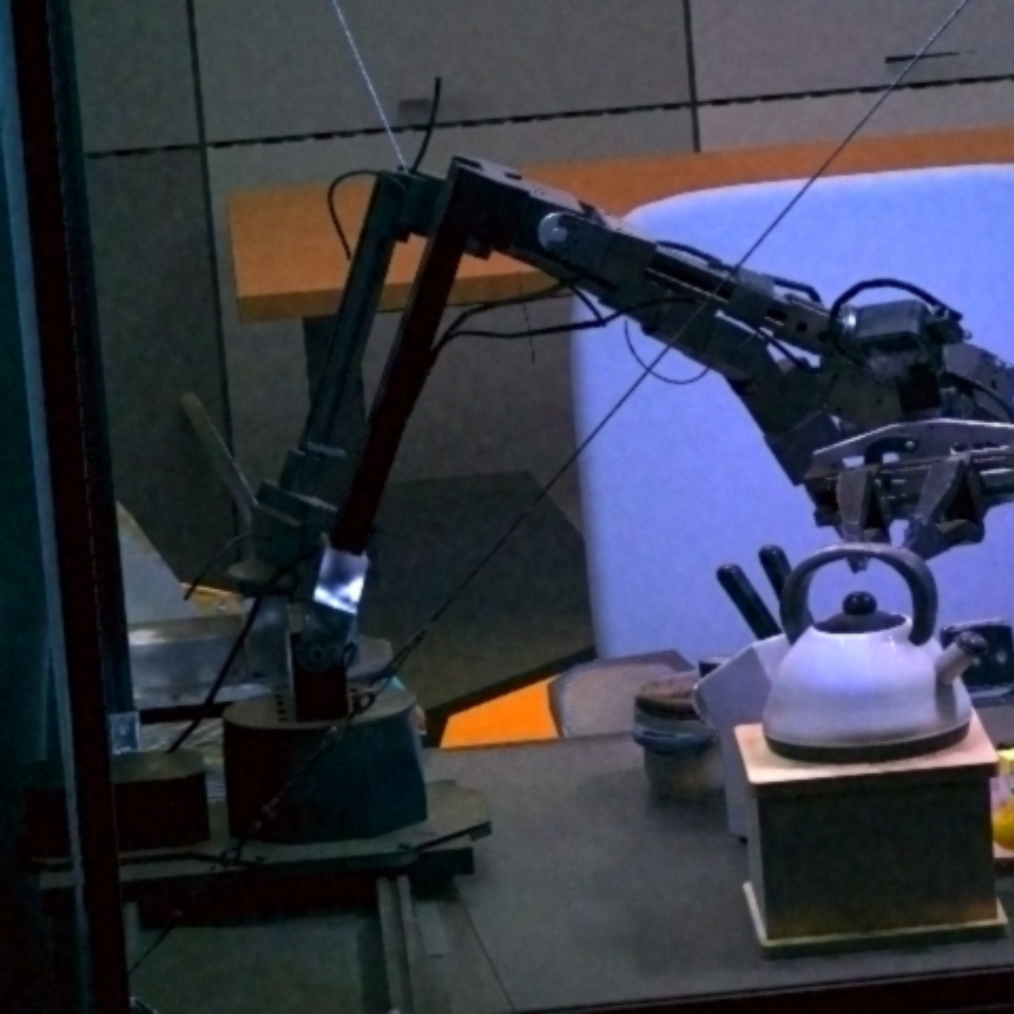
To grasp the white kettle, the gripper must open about 0.11 m.
